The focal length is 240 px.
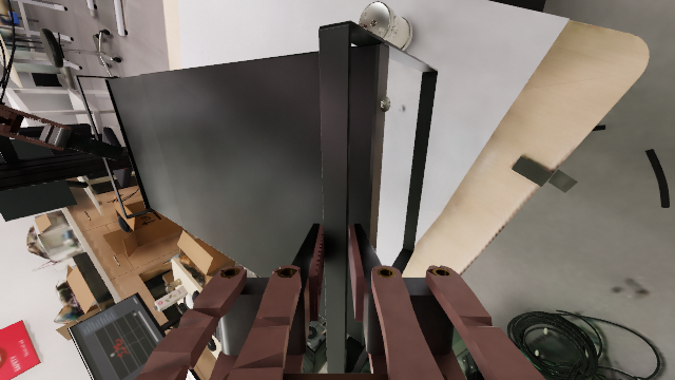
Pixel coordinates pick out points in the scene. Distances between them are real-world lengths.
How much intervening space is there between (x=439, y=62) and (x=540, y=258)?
0.937 metres

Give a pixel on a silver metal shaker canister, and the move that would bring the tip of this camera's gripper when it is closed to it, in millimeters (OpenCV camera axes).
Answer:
[401,29], offset (80, -233, 156)

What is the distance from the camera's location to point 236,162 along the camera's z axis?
0.217m

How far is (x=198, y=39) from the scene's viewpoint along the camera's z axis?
601 mm

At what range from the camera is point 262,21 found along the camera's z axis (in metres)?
0.470

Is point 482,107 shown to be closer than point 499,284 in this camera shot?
Yes

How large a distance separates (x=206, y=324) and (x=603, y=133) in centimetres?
105.5

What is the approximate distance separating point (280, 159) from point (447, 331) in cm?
14.9

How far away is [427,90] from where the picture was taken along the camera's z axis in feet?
0.789

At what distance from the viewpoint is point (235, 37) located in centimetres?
52.4

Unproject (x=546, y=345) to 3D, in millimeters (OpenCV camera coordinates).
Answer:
(849, 631, 959)

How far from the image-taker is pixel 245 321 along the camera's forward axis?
75 millimetres

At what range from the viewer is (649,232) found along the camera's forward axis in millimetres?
704

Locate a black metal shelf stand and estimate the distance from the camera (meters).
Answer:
(220, 182), 0.245 meters

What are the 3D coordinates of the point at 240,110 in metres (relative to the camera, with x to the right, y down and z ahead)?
(-0.078, -0.064, 0.191)

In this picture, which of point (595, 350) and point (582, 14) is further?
point (595, 350)

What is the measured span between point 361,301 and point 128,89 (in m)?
0.401

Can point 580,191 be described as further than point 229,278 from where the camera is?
Yes

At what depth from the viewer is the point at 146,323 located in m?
1.433
